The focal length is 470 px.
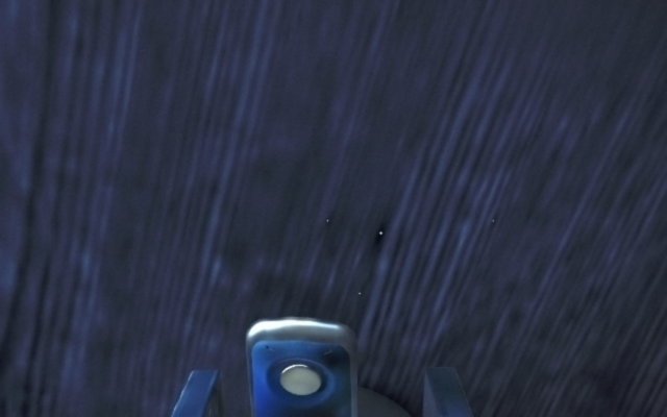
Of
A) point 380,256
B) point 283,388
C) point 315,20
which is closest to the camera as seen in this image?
point 283,388

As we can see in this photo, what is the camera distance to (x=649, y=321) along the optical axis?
0.165 meters

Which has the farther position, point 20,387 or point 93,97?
point 20,387

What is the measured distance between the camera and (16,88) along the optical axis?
136 mm

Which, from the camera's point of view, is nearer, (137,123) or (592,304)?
(137,123)

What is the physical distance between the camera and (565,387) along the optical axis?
0.567ft

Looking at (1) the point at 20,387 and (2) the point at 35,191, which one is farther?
(1) the point at 20,387

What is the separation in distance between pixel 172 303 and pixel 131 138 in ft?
0.184

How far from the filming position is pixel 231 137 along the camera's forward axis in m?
0.142

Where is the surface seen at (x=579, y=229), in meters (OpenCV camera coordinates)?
(0.080, 0.007, 0.154)

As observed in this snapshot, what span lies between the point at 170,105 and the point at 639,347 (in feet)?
0.585

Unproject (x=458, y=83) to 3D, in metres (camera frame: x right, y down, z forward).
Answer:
(0.037, -0.037, 0.139)

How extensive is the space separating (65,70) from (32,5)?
0.059 feet

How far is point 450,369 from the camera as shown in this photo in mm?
116

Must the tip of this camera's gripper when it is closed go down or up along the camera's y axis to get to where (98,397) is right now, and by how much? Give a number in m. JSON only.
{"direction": "down", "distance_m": 0.019}

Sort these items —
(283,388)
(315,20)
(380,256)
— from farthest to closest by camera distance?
1. (380,256)
2. (315,20)
3. (283,388)

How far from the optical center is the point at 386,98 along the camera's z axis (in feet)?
0.459

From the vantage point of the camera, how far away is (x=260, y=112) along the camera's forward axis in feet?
0.460

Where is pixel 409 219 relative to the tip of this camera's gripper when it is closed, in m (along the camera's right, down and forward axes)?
(0.027, -0.045, 0.027)

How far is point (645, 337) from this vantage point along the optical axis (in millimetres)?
167

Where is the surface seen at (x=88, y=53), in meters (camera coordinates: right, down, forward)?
(-0.070, -0.044, 0.134)

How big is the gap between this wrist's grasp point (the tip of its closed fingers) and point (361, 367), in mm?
46

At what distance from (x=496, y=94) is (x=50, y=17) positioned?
12.8cm

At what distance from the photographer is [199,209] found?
0.149 m

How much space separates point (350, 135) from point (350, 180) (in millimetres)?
14

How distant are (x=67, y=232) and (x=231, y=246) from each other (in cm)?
5.2

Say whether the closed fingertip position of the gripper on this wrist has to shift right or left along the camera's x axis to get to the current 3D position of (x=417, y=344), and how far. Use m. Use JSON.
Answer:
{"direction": "right", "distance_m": 0.032}
